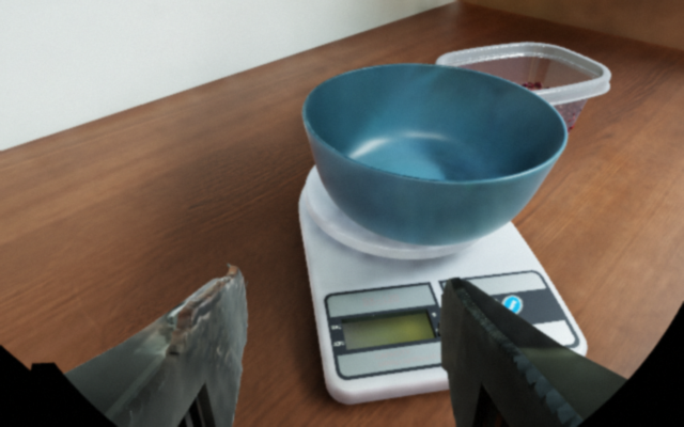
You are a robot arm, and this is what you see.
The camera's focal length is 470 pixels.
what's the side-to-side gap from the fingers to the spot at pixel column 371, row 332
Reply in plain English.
The arm's lateral step to align the jaws with the spot at pixel column 371, row 332 is 0.017 m to the right.
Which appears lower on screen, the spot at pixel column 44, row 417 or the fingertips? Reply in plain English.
In the camera image, the spot at pixel column 44, row 417 appears lower than the fingertips.
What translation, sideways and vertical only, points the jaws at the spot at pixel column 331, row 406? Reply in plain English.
Lining up the fingers on the spot at pixel column 331, row 406 means moving them 0.006 m to the left and 0.144 m down.
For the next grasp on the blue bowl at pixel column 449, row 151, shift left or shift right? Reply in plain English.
Compared with the jaws, the blue bowl is off to the right.
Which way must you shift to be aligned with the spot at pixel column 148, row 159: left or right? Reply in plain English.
Horizontally, the spot at pixel column 148, row 159 is offset from the gripper to the left.
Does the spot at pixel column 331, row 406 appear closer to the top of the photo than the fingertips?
No.
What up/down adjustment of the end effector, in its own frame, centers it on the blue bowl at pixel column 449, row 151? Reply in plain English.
In the tool frame, the vertical correction needed to align with the blue bowl at pixel column 449, row 151 is 0.075 m down.
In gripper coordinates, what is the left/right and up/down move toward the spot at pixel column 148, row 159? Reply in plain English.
The in-plane displacement from the gripper axis to the spot at pixel column 148, row 159 amounts to 0.185 m to the left and 0.105 m down.
